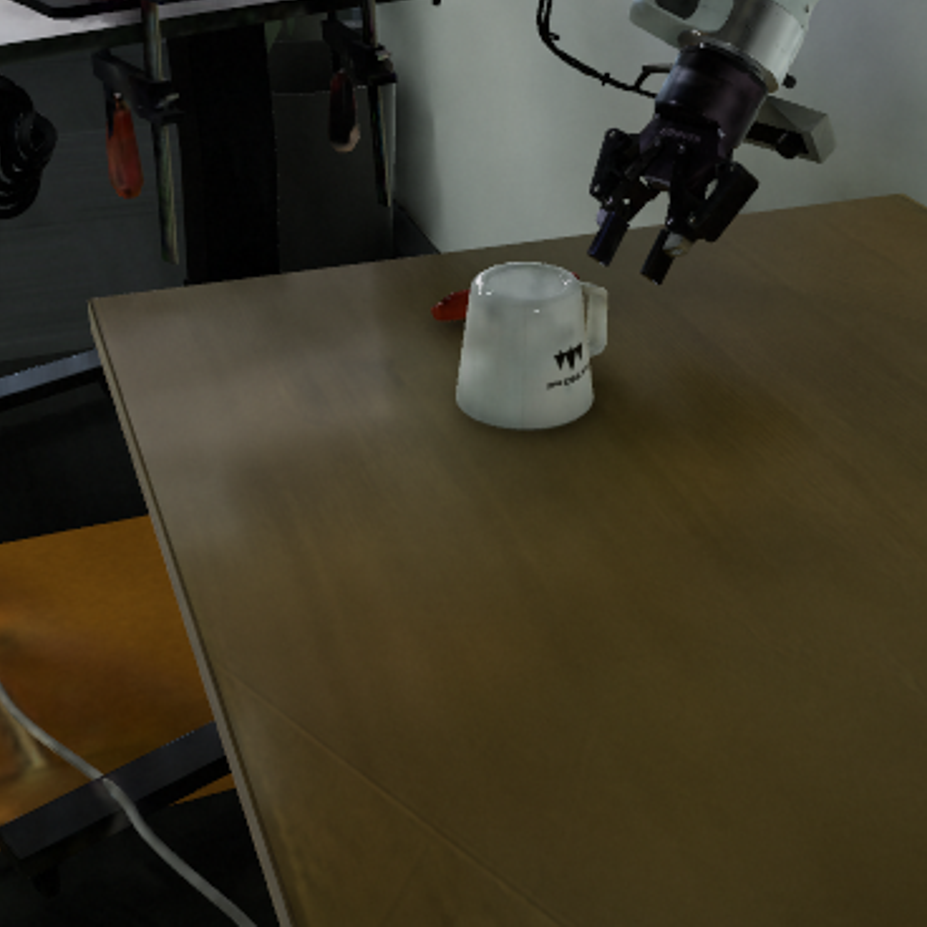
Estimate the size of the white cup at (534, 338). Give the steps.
Physical size ≈ 11.7 cm
Endpoints: (522, 430), (545, 264)
Size in the image = √((545 − 522)² + (430 − 264)²) = 168 px
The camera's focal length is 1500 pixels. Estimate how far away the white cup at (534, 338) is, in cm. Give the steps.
Depth = focal length × physical size ÷ size in the image = 1500 × 11.7 ÷ 168 = 104.5 cm
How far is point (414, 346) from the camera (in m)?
1.116
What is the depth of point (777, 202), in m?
1.707
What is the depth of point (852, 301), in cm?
122.8
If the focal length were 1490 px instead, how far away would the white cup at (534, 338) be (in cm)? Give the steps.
Depth = focal length × physical size ÷ size in the image = 1490 × 11.7 ÷ 168 = 103.8 cm
